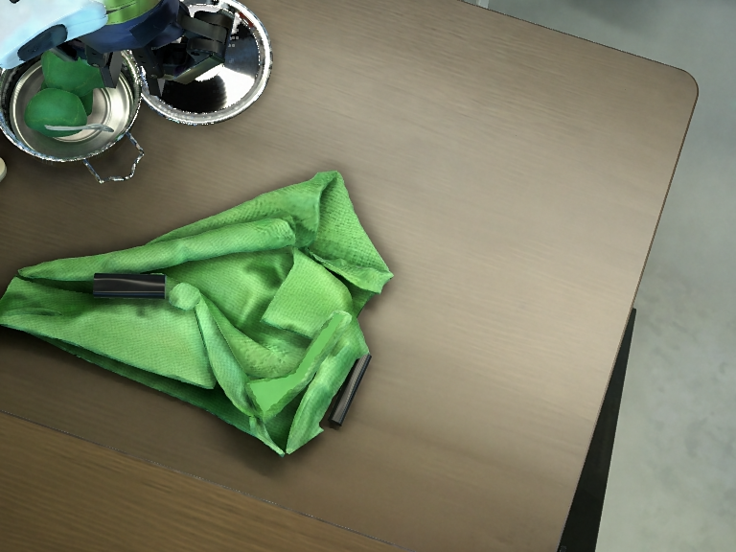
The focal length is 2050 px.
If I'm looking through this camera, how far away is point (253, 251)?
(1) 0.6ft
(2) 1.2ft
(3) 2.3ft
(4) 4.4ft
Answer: (4) 4.4ft
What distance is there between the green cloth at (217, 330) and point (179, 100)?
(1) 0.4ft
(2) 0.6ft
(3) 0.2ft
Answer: (2) 0.6ft
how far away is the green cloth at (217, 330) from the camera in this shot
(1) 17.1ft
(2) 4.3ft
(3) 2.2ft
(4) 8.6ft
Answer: (2) 4.3ft
